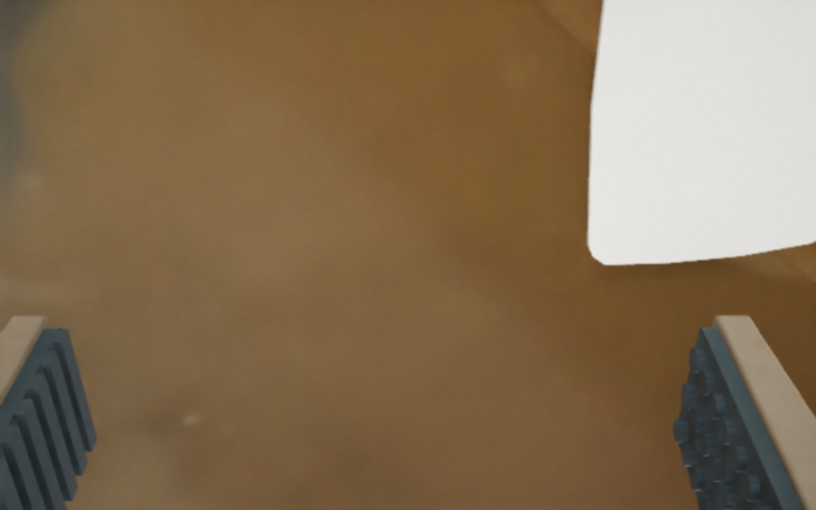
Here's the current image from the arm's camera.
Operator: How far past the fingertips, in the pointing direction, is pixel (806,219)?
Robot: About 0.037 meters.
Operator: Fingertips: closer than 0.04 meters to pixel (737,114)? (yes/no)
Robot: No.
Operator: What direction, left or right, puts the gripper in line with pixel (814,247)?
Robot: Right.
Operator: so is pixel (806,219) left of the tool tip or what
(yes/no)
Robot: No.
